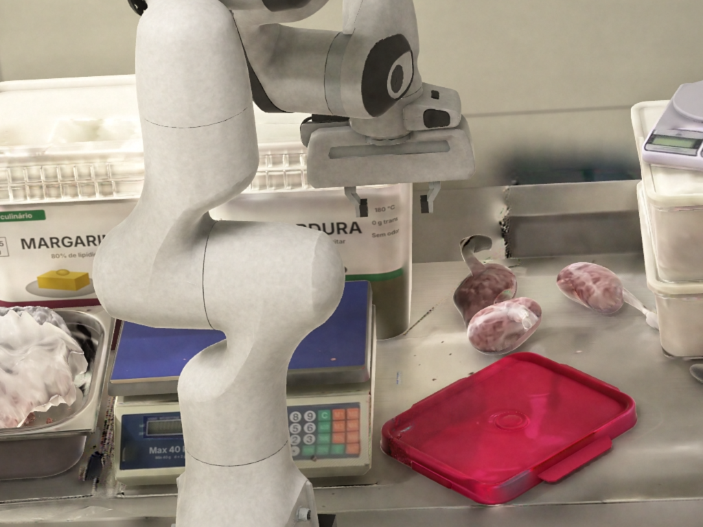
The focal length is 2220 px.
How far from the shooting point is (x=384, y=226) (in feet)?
9.51

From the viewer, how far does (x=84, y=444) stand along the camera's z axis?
109.44 inches

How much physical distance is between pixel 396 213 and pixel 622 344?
13.72 inches

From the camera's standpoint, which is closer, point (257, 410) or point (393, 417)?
point (257, 410)

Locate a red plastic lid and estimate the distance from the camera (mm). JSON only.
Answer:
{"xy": [496, 427], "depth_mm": 2749}

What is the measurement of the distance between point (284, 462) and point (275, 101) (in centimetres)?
43.7

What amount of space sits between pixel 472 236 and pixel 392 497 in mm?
532

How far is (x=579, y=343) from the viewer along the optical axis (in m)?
2.95

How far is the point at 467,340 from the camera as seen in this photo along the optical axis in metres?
2.98

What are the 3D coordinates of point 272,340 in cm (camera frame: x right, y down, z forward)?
(-7.8, 7.7, 219.8)

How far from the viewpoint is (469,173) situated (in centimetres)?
262.2

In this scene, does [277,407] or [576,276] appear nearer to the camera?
[277,407]

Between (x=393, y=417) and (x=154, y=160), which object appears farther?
(x=393, y=417)

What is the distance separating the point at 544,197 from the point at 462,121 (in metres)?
0.55

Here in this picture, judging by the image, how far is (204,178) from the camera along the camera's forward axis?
2.11 m

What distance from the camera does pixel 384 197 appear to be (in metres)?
2.88

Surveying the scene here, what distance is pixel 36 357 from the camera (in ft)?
9.33

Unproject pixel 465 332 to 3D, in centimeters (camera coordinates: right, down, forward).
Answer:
(15.4, 9.3, 299.7)
